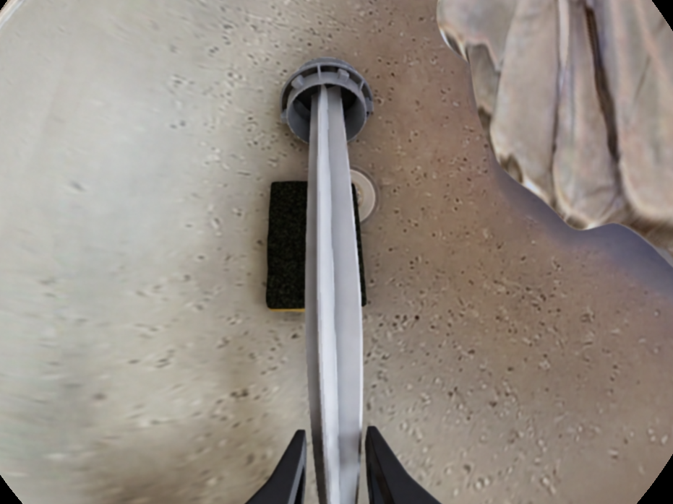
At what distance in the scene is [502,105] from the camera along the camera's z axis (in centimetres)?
10.9

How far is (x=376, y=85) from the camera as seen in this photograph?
0.801 feet

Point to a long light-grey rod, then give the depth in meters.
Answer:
(325, 102), 0.204 meters

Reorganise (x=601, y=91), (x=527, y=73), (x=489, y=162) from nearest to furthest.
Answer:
(x=601, y=91) < (x=527, y=73) < (x=489, y=162)

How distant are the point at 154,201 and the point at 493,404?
11.46 inches

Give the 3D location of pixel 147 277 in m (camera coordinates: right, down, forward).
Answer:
(-0.139, 0.020, 0.171)

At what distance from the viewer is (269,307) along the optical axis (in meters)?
0.20

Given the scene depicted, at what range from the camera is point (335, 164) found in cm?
16.7

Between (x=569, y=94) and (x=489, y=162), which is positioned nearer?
(x=569, y=94)

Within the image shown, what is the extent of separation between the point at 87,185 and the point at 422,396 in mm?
285

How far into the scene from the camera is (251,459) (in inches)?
4.83

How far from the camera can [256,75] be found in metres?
0.22

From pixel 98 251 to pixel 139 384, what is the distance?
97 millimetres

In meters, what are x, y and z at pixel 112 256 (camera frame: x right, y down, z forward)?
(-0.161, 0.005, 0.154)

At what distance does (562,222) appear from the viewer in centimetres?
17.5

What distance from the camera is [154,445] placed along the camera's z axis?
10.2cm

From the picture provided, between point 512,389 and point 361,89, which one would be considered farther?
point 361,89

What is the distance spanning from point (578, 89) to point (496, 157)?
3.18 inches
